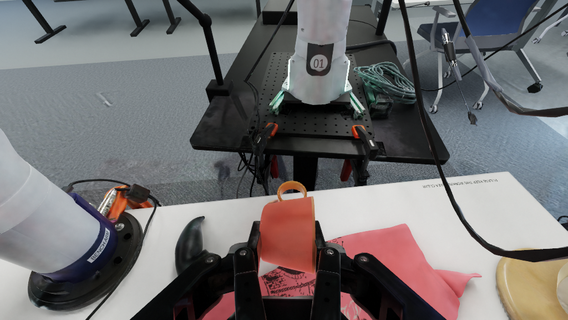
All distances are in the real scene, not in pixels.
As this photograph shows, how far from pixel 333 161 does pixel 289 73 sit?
39.00 inches

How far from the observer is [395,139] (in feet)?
1.745

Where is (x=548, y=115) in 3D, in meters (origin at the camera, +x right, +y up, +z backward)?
(0.170, 0.029, -0.144)

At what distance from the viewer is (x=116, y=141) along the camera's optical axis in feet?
5.543

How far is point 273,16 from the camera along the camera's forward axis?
3.473 ft

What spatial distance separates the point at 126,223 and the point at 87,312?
0.431ft

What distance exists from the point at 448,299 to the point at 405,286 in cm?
28.1

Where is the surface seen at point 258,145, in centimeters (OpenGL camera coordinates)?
(-5.2, 3.0, -46.4)

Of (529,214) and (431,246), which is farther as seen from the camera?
(529,214)

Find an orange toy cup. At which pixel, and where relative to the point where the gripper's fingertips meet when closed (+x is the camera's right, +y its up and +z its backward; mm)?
(292, 232), offset (4, 7, 27)

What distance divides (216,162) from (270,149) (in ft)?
3.550

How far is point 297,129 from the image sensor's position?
0.543 metres

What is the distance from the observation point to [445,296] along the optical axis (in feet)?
0.982

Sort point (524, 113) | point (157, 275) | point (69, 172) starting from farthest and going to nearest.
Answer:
point (69, 172)
point (157, 275)
point (524, 113)

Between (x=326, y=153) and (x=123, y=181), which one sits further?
(x=123, y=181)

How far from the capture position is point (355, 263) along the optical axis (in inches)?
5.01

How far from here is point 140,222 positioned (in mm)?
422

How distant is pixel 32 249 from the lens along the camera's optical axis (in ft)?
0.878
